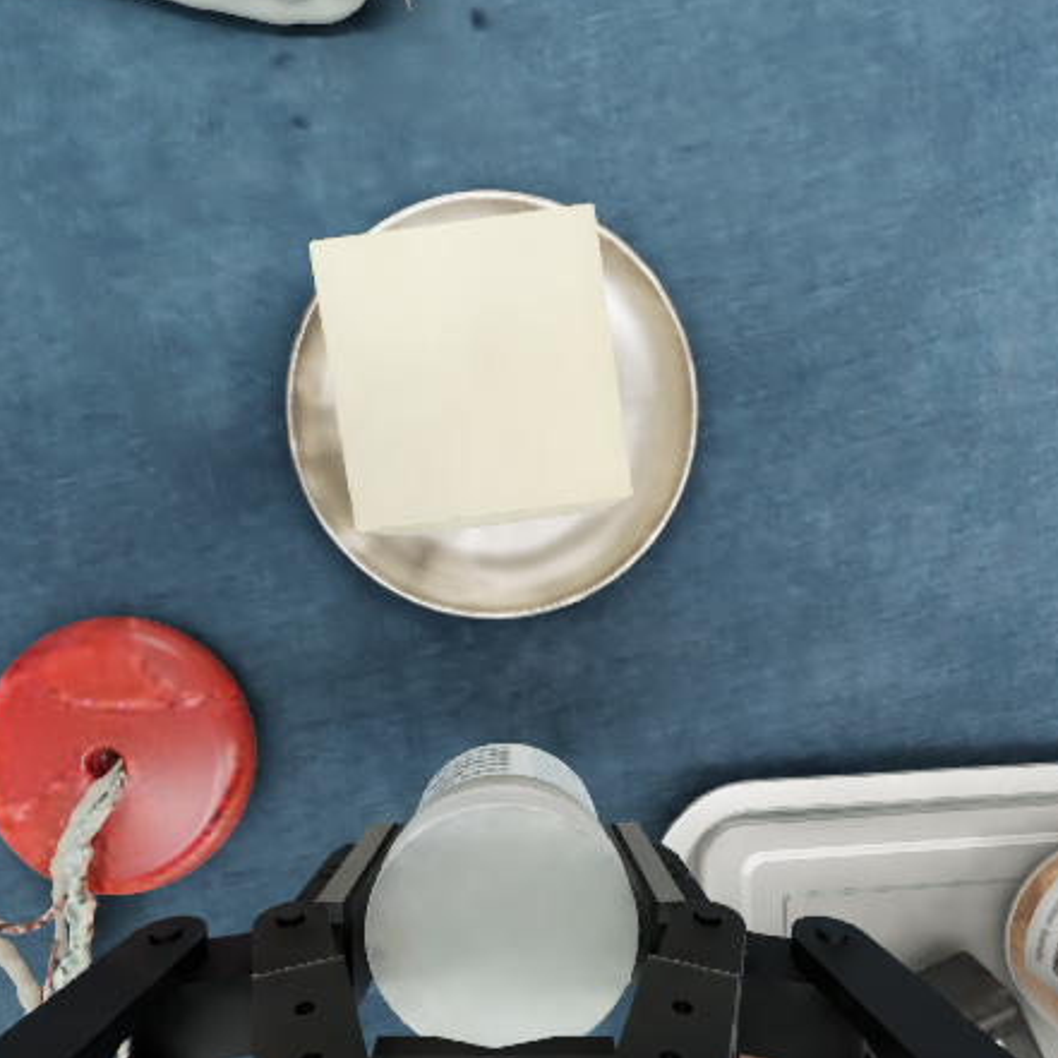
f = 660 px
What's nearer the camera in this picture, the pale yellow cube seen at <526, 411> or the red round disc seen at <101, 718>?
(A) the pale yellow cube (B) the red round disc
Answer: (A) the pale yellow cube
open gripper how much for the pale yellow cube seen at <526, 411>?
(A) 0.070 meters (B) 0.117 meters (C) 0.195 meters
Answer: (A) 0.070 meters
